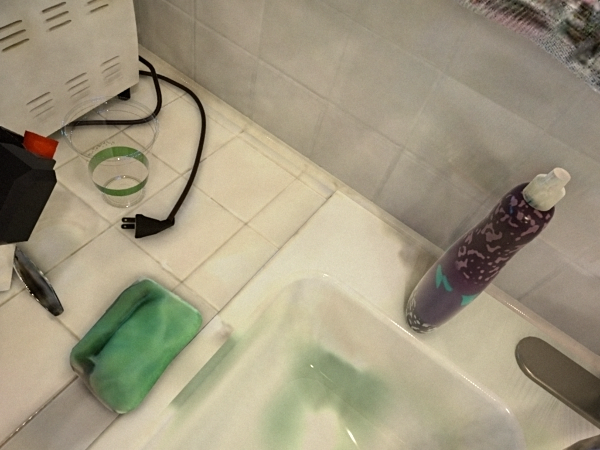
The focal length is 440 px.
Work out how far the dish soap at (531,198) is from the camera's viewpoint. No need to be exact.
14 inches or so.

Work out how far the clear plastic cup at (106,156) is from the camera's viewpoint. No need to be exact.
21 inches or so.

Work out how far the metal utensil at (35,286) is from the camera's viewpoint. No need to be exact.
18 inches or so.

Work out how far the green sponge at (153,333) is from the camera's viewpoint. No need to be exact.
17 inches or so.

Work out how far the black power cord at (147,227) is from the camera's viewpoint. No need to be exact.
20 inches or so.

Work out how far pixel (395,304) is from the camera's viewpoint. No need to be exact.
21 inches or so.

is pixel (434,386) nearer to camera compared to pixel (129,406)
No

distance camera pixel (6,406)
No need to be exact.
Around 15 inches.

